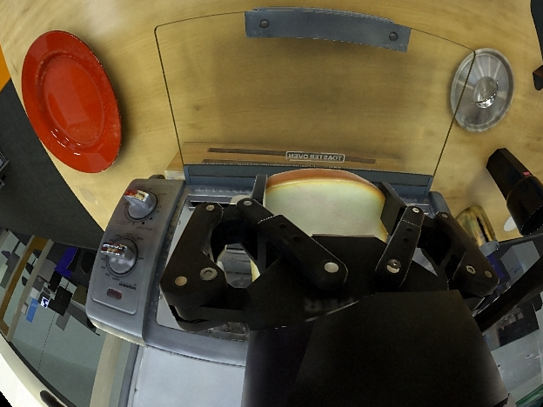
The black cup at (521, 188) sits 7.1 in from the camera.
In this image, the depth of pixel (288, 251) is roughly 3.3 in.
Pixel (440, 291) lies at roughly 1.6 in from the camera.
The black cup at (521, 188) lies at a distance from the red plate at (70, 103) of about 26.6 in.
The red plate at (70, 103) lies at roughly 9.8 in from the camera.
Along the camera's viewing axis, pixel (146, 187) is 9.7 in out.
